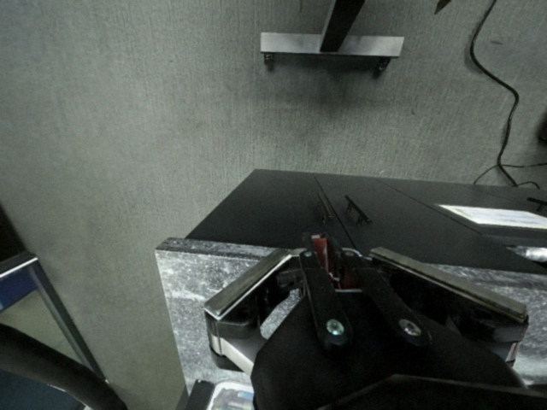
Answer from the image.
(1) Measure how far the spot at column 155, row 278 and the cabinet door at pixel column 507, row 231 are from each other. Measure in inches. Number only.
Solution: 78.6
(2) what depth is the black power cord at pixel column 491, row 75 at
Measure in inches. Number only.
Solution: 31.7
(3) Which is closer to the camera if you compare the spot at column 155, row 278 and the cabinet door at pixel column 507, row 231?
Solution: cabinet door at pixel column 507, row 231
